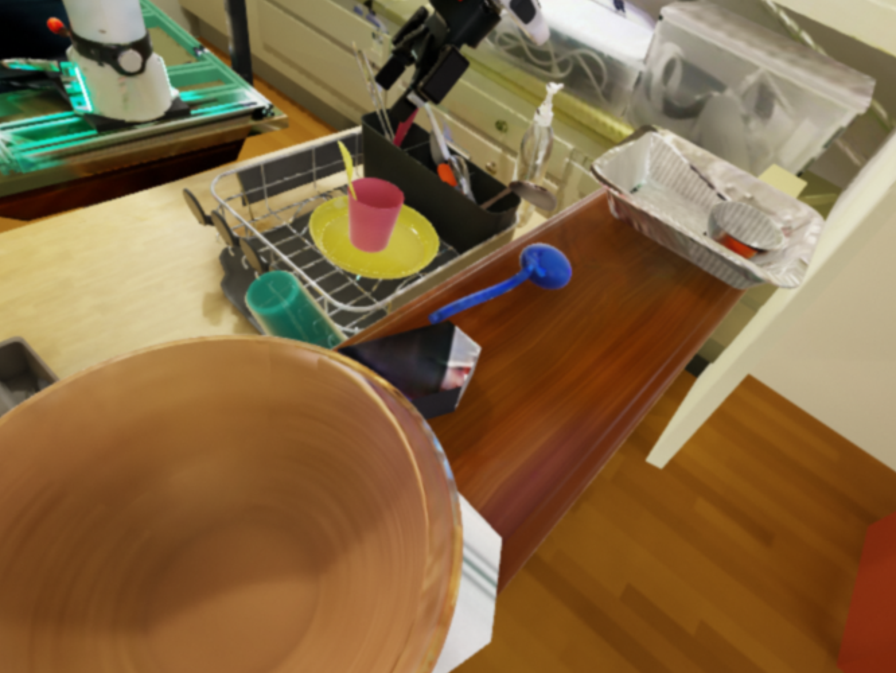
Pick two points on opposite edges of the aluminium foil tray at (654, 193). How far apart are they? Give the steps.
Physical span ≈ 33.4 cm
Opposite edges: (602, 156), (808, 266)
Apparent span = √((808 - 602)² + (266 - 156)²) = 234 px
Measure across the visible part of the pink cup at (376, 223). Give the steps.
Physical span ≈ 10.4 cm
Opposite edges: (376, 179), (376, 253)
Apparent span = 253 - 179 = 74 px
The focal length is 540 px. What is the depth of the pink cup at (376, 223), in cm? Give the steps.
Distance from the camera = focal length · physical span / apparent span = 540 · 10.4 / 74 = 75.9 cm
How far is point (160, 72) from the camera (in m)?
1.045
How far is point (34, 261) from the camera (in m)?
0.733
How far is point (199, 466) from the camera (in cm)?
40.8
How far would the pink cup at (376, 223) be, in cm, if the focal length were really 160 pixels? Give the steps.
Distance from the camera = focal length · physical span / apparent span = 160 · 10.4 / 74 = 22.5 cm
